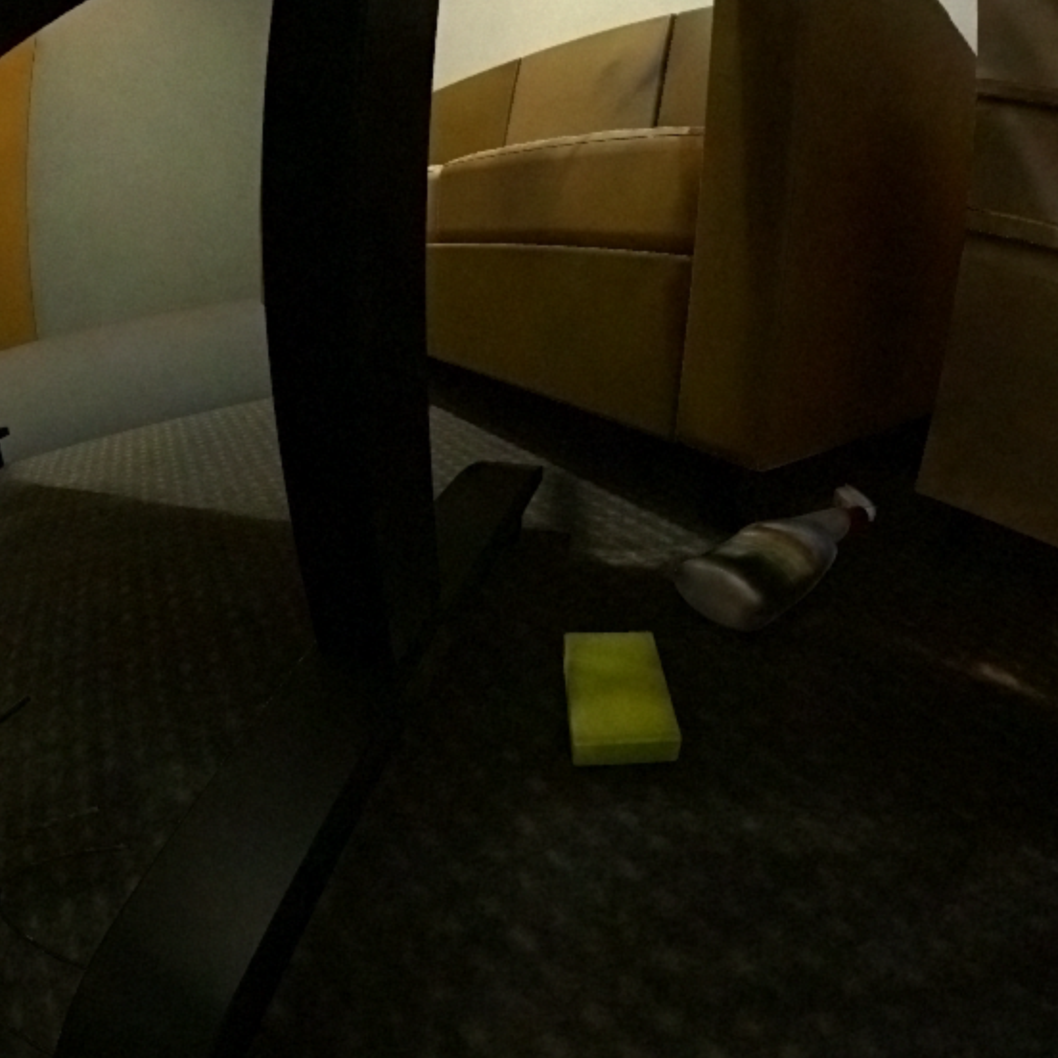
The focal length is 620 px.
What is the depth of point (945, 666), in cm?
46.8
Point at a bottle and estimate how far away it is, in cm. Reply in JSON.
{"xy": [746, 579], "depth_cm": 48.4}
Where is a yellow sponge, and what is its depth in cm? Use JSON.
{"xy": [612, 683], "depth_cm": 40.8}
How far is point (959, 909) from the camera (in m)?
0.26
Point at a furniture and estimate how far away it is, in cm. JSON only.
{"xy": [1055, 46], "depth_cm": 33.7}
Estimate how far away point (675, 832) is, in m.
0.32
